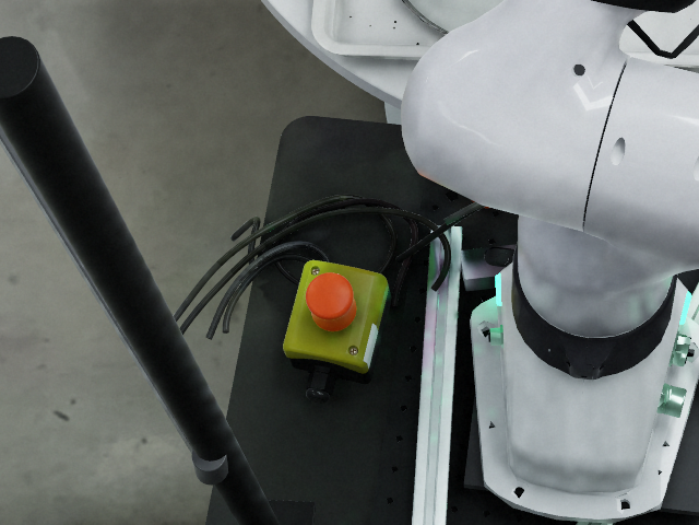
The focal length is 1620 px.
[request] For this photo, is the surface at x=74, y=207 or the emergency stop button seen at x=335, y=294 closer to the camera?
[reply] the surface at x=74, y=207
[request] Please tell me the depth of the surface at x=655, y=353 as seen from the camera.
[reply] 3.9 feet
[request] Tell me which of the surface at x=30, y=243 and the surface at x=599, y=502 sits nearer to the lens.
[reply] the surface at x=599, y=502
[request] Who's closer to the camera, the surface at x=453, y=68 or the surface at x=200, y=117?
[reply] the surface at x=453, y=68
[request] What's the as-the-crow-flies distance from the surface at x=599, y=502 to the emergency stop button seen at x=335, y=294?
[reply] 0.8 feet
